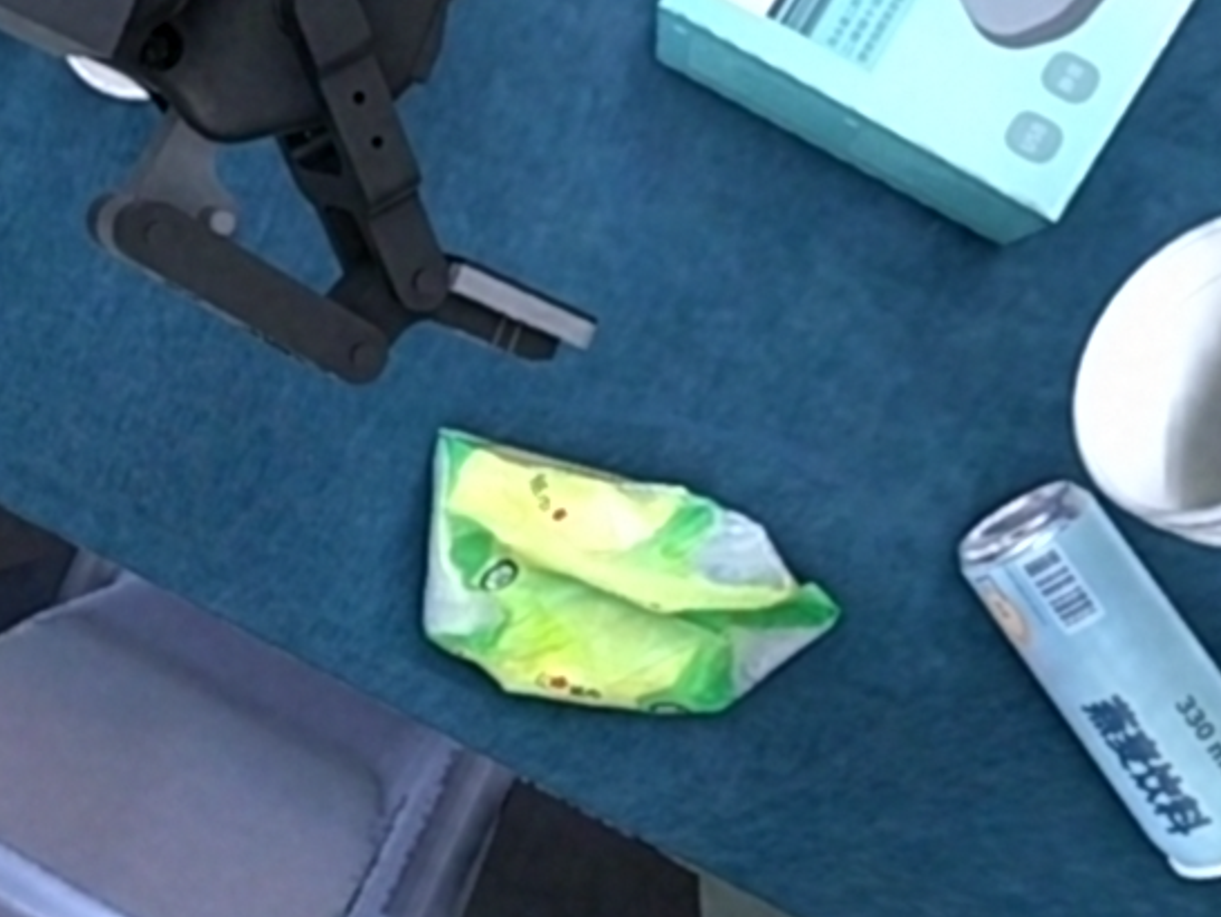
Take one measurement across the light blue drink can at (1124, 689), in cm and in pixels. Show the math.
Real size ≈ 5.4 cm
Edges: (1073, 726), (1195, 639)
Size in the image = sqrt((1195 - 1073)^2 + (726 - 639)^2) = 150 px
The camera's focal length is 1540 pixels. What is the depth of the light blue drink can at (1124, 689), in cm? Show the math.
Distance from the camera = focal length * real size / size in the image = 1540 * 5.4 / 150 = 55.4 cm
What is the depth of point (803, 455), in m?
0.637
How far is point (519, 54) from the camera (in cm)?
66.7
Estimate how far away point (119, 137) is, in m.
0.698
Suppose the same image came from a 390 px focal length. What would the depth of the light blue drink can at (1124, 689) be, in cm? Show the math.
Distance from the camera = focal length * real size / size in the image = 390 * 5.4 / 150 = 14.0 cm
